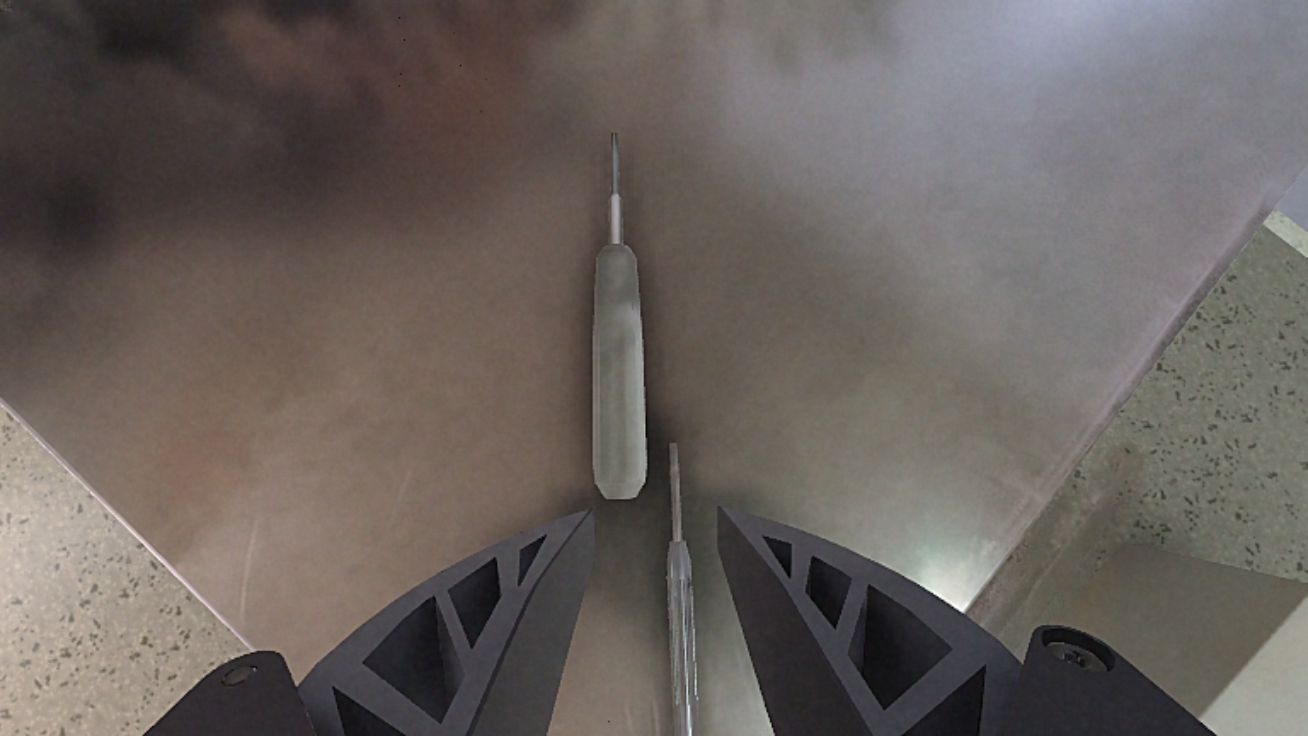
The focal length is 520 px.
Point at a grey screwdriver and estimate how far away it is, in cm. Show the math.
Position in the image: (612, 341)
Endpoints: (619, 197), (619, 499)
Span in pixels = 499 - 197 = 302 px
True span ≈ 7.9 cm
Distance = focal length · true span / span in pixels = 520 · 7.9 / 302 = 13.6 cm
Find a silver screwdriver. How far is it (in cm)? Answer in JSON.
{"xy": [683, 651], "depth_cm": 12.7}
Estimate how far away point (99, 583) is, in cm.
100.4
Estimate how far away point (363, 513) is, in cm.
13.8
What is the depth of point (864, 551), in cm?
13.7
